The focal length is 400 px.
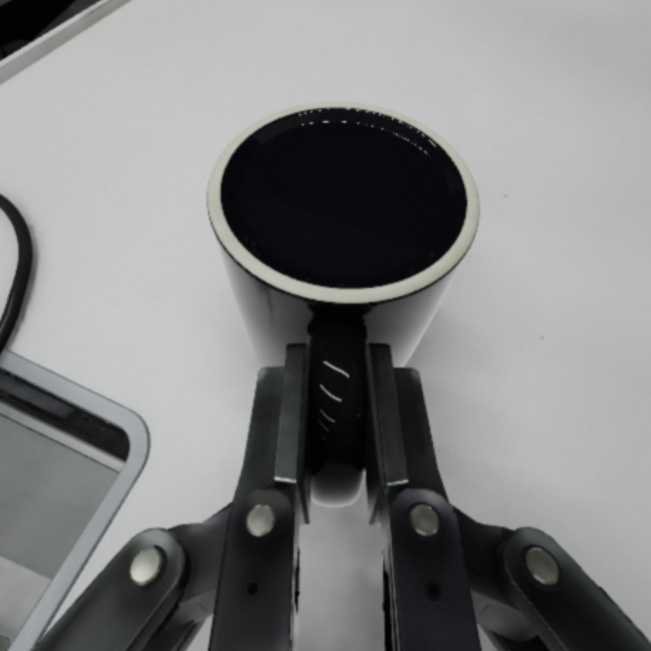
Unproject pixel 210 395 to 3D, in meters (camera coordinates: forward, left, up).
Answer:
(0.188, 0.052, -0.027)

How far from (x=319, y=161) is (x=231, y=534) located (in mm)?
101

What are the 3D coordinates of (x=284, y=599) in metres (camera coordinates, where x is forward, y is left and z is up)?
(0.071, 0.006, -0.041)

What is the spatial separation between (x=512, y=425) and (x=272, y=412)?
131mm

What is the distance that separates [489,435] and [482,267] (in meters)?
0.089

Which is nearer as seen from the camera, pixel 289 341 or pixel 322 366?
pixel 322 366

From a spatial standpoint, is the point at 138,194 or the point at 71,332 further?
the point at 138,194

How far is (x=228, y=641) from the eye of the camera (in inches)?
2.68

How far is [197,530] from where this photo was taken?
83 mm

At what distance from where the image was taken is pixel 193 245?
8.64 inches

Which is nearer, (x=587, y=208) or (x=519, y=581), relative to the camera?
(x=519, y=581)

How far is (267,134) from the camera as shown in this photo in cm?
12.5

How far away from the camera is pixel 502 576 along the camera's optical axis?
74mm

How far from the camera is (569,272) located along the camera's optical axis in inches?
8.66

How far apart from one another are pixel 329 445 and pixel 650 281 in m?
0.222

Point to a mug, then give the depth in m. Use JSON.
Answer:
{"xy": [332, 247], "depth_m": 0.109}

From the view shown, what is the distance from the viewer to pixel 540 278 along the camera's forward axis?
21.8 cm

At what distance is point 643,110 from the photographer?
0.929 ft
